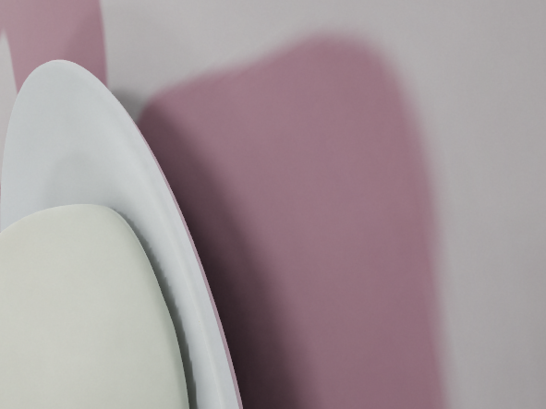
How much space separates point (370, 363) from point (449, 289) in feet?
0.059

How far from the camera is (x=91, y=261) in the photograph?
0.386ft

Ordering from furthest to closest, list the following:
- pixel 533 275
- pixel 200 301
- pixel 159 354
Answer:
pixel 159 354, pixel 200 301, pixel 533 275

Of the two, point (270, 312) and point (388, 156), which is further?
point (270, 312)

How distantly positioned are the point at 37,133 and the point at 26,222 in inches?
1.44

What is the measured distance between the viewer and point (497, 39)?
64mm

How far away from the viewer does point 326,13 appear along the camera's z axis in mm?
84

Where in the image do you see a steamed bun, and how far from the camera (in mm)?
(57, 379), 109 mm

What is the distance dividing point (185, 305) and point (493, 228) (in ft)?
0.204

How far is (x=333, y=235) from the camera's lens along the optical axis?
0.088m

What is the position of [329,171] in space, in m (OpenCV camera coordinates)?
(0.008, -0.005, 0.087)

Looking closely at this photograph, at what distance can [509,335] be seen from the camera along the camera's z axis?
6.7 cm

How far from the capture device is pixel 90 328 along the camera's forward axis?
11.1cm

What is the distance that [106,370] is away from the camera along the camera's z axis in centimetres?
10.9

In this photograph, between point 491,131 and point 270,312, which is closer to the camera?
point 491,131

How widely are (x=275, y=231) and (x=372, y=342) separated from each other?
2.5 cm

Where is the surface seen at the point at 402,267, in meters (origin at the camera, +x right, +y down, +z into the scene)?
(0.016, 0.008, 0.078)

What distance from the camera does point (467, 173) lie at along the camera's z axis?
0.069 metres
